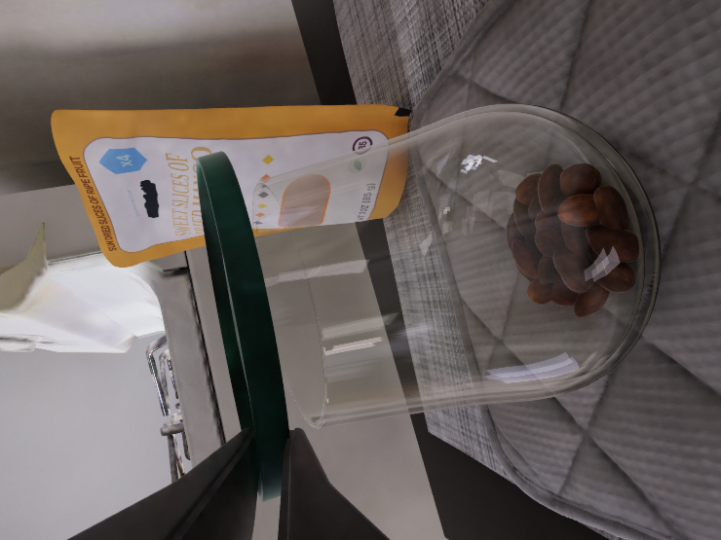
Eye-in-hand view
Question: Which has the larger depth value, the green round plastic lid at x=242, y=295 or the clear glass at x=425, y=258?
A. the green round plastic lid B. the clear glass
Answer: B.

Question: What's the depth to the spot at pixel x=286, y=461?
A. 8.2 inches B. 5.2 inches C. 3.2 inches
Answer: C.

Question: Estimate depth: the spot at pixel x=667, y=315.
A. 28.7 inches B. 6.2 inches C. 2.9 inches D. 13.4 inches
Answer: B.

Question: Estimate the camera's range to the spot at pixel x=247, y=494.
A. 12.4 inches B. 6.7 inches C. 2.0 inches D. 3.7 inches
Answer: D.

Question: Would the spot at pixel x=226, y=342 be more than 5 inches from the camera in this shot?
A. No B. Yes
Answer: B.

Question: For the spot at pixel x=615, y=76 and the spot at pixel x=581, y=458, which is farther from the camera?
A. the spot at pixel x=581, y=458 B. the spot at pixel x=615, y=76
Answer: A.

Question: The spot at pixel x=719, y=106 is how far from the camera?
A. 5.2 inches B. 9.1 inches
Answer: A.

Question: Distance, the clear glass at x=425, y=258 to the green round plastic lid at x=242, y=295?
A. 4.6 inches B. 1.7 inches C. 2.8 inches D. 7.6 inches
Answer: B.

